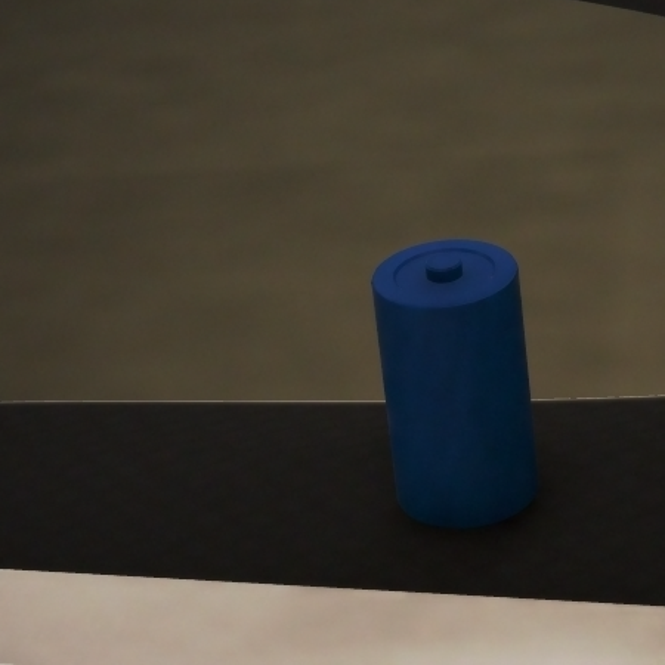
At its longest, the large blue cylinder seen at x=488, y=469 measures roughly 6.6 centimeters.
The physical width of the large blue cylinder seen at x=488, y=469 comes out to 3.3 centimeters.
